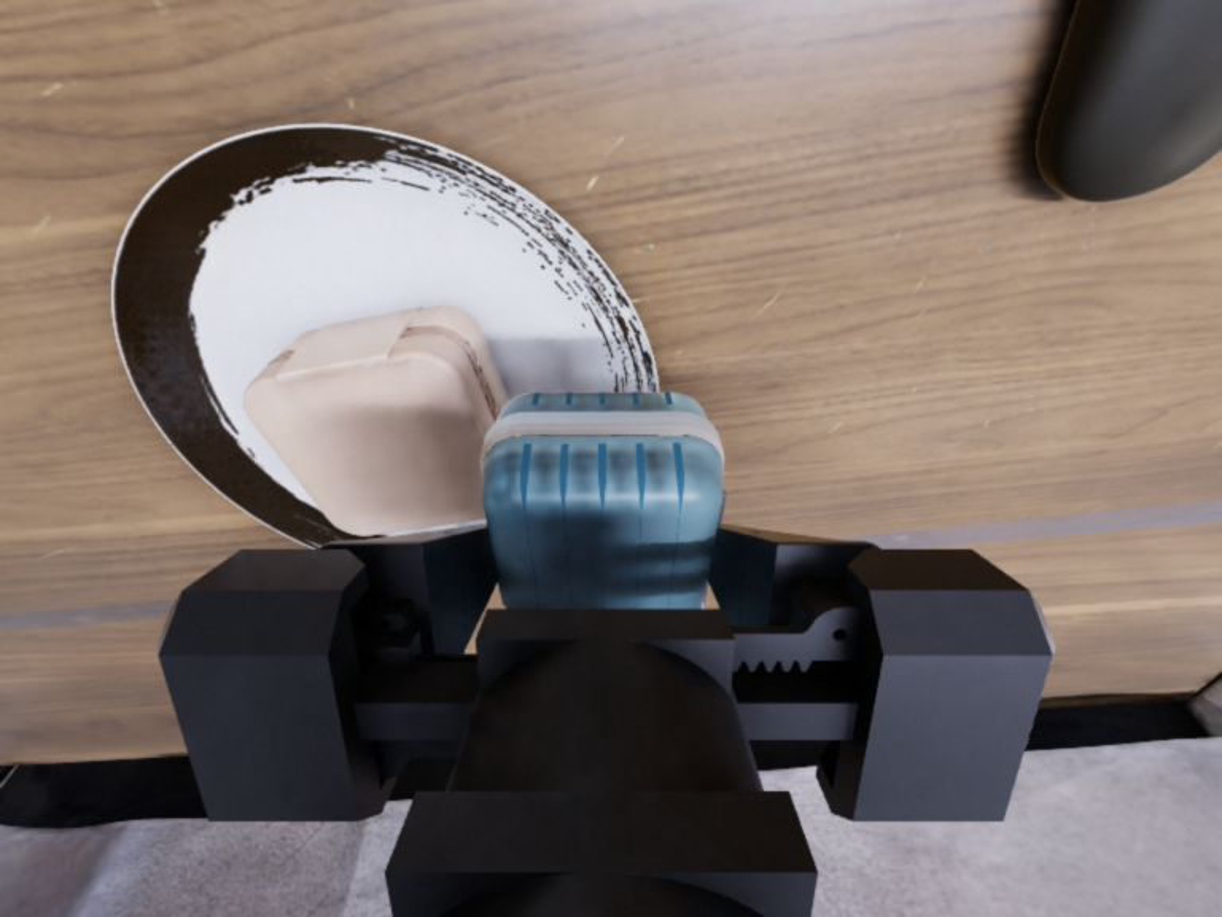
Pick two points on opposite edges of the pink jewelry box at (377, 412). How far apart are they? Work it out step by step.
Real size ~ 10.5 cm
Endpoints: (359, 318), (400, 531)
Size in the image = sqrt((400 - 359)**2 + (531 - 318)**2) = 217 px
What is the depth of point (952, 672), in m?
0.105
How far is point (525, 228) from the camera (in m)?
0.218
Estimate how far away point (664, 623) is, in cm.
10.2
